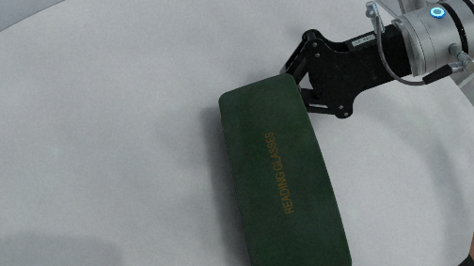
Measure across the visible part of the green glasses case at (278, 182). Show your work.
Physical size ≈ 6.6 cm
Endpoints: (235, 193), (327, 171)
Apparent size = sqrt((327 - 235)^2 + (193 - 171)^2) = 95 px
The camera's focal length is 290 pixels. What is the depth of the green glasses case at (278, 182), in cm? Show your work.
Depth = focal length * physical size / apparent size = 290 * 6.6 / 95 = 20.1 cm
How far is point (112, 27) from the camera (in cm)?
27.7
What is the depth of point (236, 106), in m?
0.23
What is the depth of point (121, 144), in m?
0.23
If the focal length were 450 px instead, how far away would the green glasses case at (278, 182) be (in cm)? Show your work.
Depth = focal length * physical size / apparent size = 450 * 6.6 / 95 = 31.3 cm
